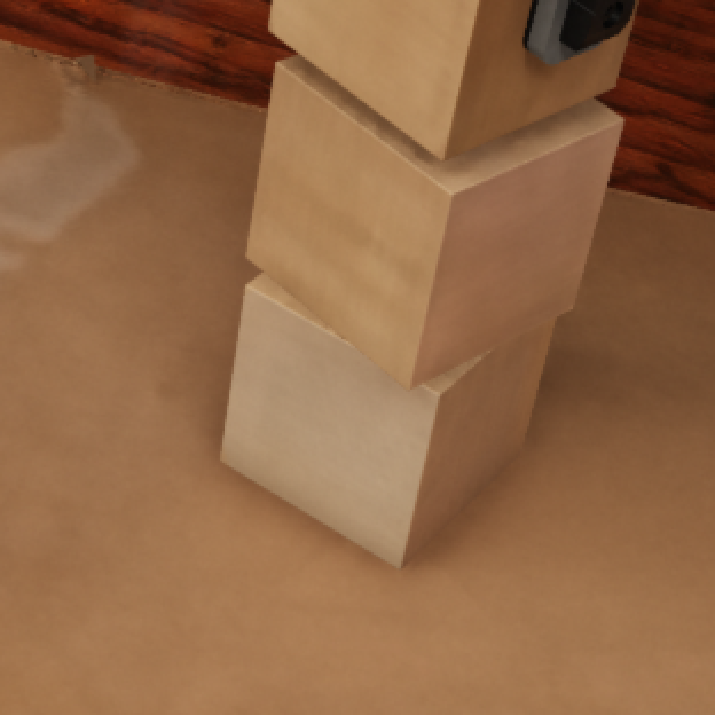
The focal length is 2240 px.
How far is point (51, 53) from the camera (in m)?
0.723
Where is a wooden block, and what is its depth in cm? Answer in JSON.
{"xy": [404, 457], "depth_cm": 54.9}
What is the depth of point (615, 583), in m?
0.580
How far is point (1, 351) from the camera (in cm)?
61.0
